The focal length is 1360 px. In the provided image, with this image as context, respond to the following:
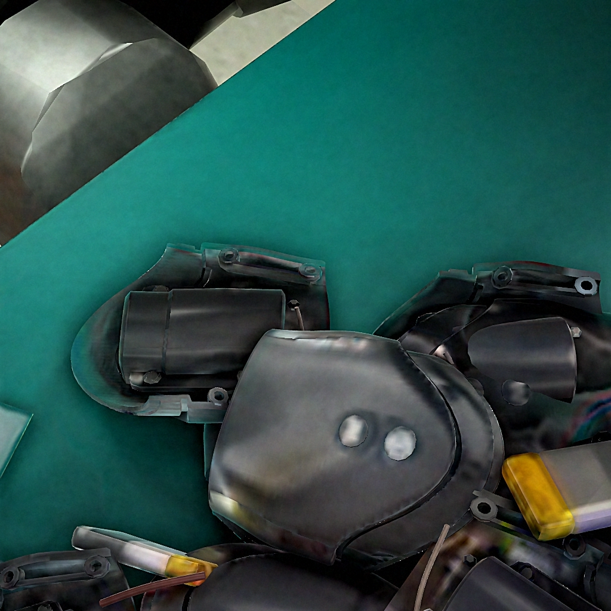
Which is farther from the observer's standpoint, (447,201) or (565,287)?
(447,201)

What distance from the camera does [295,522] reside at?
0.959 feet

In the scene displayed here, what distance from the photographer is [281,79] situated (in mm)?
392

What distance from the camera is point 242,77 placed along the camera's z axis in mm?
392

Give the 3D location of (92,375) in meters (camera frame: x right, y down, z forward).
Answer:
(-0.052, 0.017, 0.333)

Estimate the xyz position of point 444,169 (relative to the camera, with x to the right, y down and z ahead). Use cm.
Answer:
(3.9, -3.8, 37.8)

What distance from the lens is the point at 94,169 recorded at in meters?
0.451

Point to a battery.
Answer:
(551, 478)

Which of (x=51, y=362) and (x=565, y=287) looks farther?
(x=51, y=362)

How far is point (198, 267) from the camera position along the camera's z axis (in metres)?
0.344

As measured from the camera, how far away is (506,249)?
36.6 centimetres

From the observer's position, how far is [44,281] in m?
0.361

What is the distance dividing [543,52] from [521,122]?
0.026 m

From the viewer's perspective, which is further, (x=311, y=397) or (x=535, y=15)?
(x=535, y=15)

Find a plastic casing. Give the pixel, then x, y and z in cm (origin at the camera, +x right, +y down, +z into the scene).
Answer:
(357, 450), at (1.1, 3.1, 29.0)

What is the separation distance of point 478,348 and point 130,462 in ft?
0.299

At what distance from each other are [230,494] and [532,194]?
131 mm

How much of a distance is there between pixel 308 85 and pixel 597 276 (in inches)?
4.31

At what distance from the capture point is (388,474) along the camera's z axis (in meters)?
0.287
